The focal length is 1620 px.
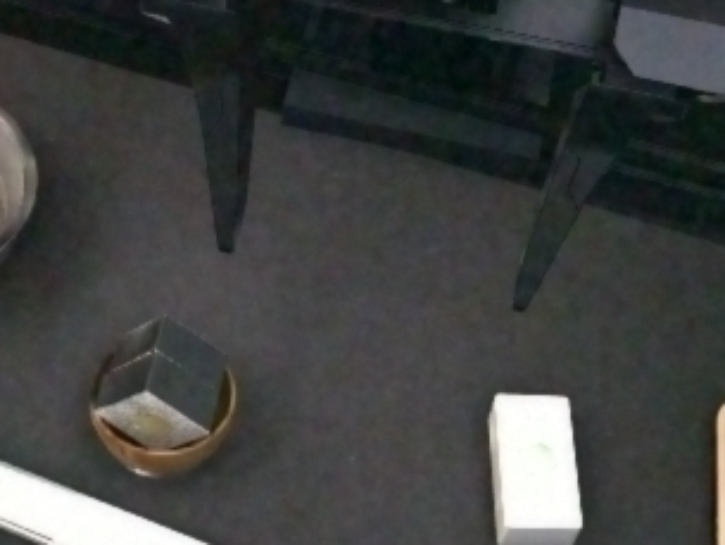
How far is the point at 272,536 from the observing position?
2.417 feet

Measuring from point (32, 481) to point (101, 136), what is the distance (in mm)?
213

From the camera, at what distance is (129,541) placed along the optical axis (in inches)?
28.36

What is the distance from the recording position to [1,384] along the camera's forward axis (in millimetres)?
770

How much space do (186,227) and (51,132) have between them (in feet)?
0.309

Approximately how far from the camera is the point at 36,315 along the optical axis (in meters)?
0.795

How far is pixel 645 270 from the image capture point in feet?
2.790

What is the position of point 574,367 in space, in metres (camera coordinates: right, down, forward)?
(0.106, 0.048, 0.809)

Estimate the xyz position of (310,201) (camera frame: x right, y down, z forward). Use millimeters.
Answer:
(-27, -37, 855)

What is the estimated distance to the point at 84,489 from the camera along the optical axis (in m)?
0.741

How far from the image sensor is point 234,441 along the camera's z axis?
2.507 feet

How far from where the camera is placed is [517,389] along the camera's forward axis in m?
0.798

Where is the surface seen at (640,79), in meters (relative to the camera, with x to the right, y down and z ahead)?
(0.080, -0.055, 0.465)

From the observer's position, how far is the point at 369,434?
2.539 feet
